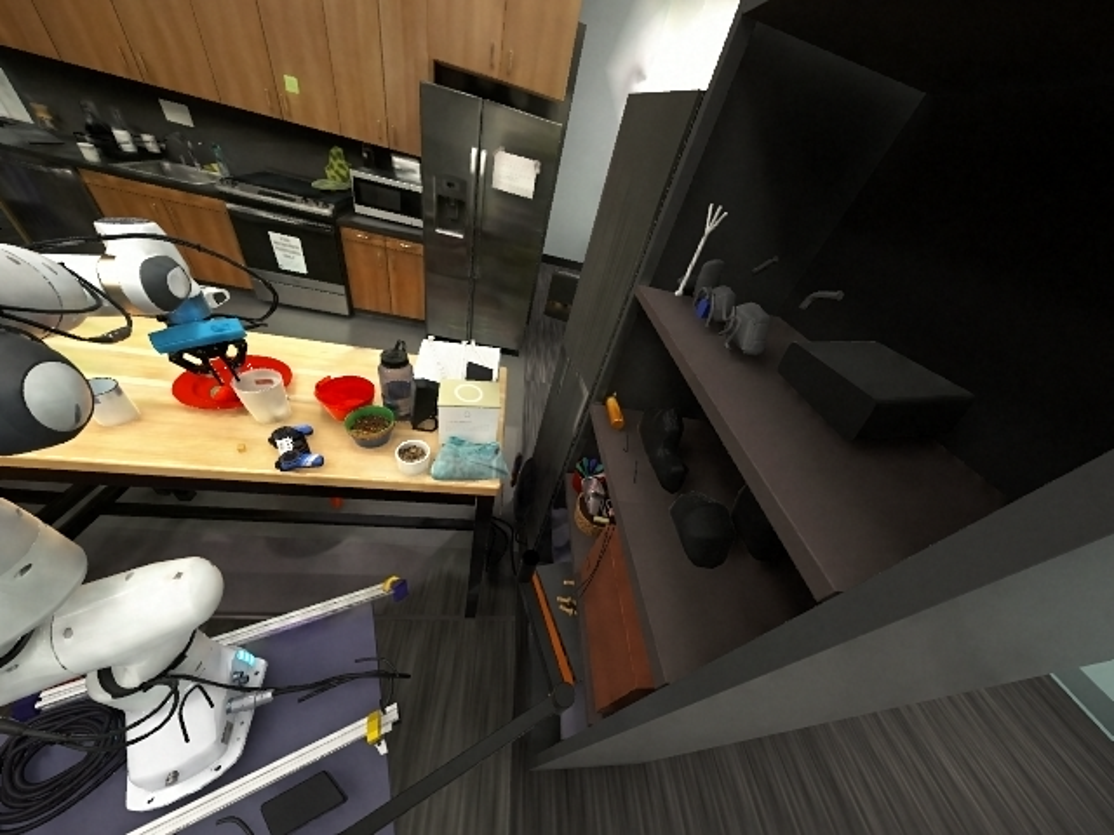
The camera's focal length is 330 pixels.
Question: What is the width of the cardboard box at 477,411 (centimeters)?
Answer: about 16.1 centimeters

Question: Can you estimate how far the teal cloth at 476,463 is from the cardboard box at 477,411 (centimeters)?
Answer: about 14.3 centimeters

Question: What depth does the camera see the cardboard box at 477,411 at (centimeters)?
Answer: about 91.5 centimeters

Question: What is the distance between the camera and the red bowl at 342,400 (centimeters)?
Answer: about 100.8 centimeters

